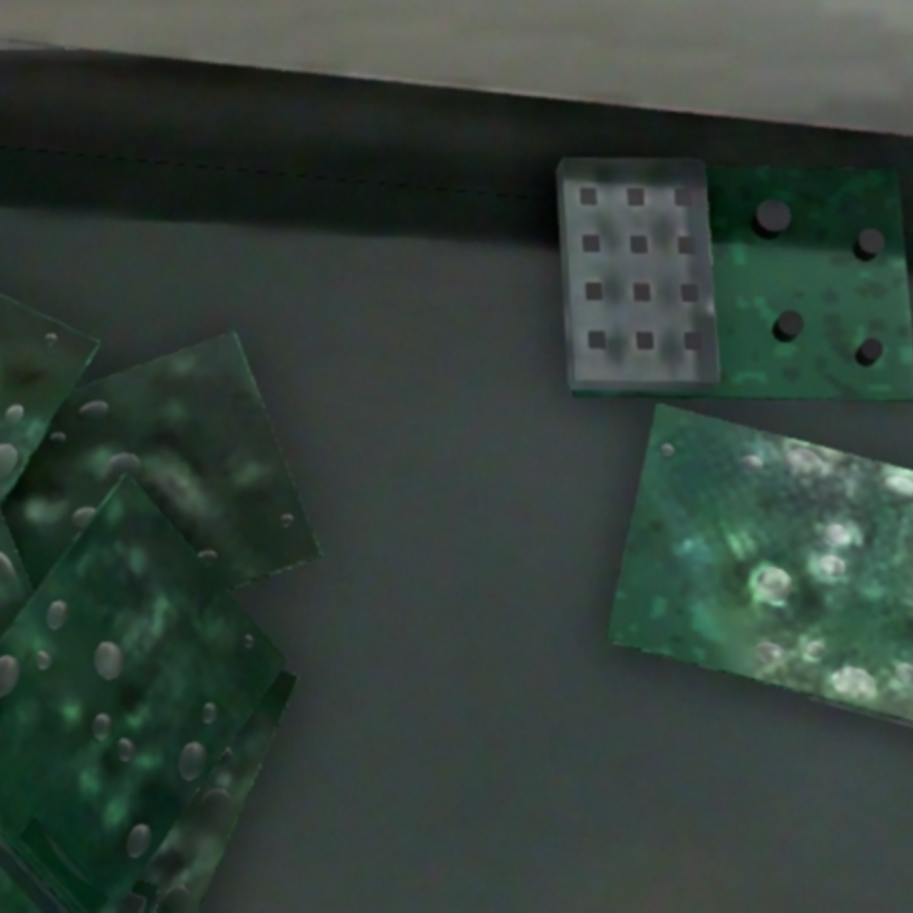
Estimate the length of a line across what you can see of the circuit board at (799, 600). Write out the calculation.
Physical span ≈ 5.6 cm
Endpoints: (777, 687), (839, 451)
Span in the image = √((839 - 777)² + (687 - 451)²) = 244 px
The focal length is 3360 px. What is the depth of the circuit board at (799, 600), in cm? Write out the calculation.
Distance from the camera = focal length · physical span / span in the image = 3360 · 5.6 / 244 = 77.1 cm
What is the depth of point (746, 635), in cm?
73.3
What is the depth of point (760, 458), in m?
0.746
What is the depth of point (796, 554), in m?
0.739
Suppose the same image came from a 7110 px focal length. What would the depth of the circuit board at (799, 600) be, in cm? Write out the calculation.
Distance from the camera = focal length · physical span / span in the image = 7110 · 5.6 / 244 = 163.2 cm
